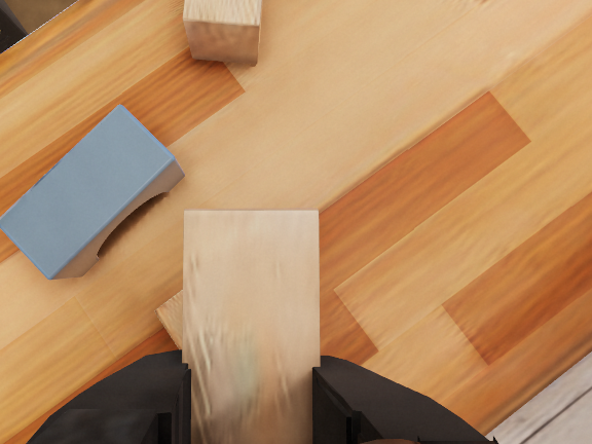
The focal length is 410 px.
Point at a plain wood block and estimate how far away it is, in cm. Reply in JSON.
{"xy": [251, 310], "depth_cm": 8.4}
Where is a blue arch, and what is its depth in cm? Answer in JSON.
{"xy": [120, 167], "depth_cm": 14.3}
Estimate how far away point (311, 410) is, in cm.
8.3
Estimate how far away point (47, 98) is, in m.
0.178
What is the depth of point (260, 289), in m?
0.085
